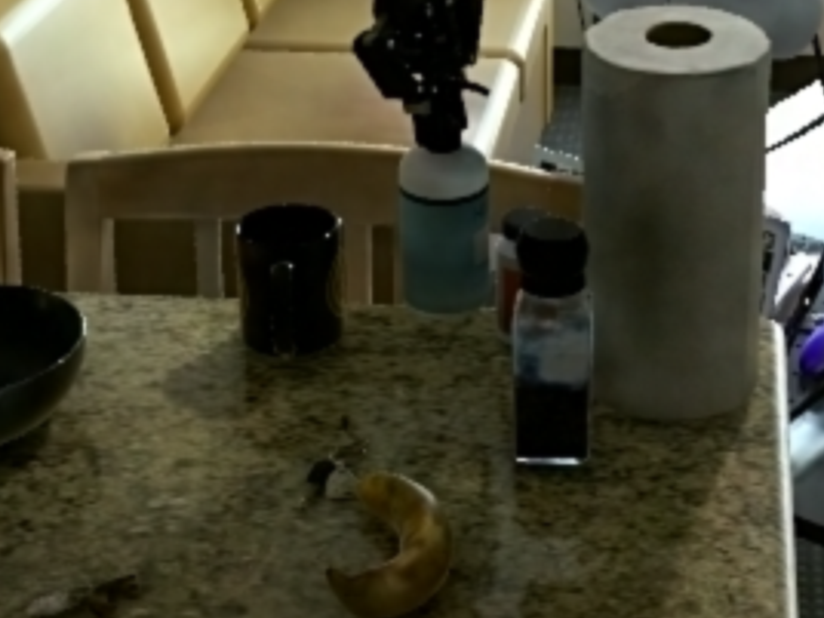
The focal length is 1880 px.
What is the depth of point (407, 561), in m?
1.187
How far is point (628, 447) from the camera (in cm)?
138.2
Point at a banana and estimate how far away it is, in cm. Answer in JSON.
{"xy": [379, 585], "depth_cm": 116.8}
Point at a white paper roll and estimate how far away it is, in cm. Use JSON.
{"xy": [705, 284], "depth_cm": 137.5}
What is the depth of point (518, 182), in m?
1.668
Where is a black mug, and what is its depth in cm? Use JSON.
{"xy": [269, 269], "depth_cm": 146.7}
